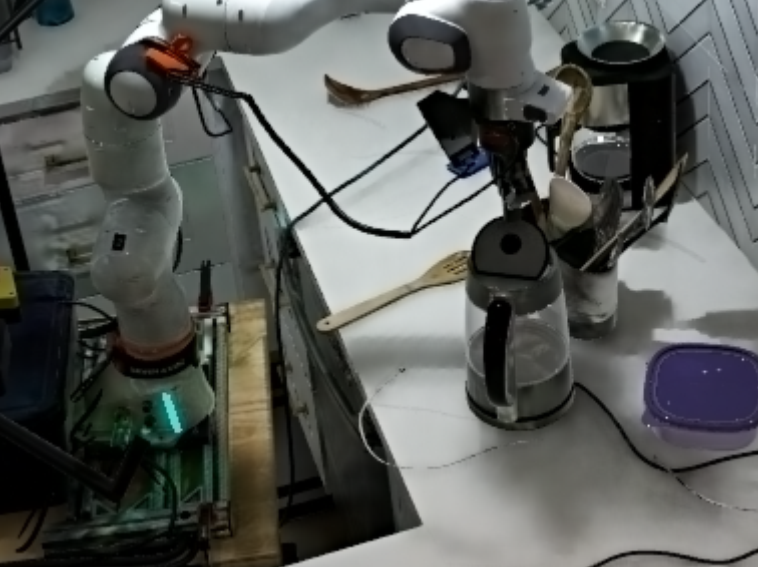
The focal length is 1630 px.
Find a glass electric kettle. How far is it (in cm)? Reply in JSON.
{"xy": [502, 313], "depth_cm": 214.2}
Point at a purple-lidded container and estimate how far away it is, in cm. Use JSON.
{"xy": [694, 389], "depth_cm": 221.8}
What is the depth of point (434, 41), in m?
2.01
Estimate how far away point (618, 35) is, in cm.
264.1
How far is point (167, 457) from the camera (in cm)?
252.3
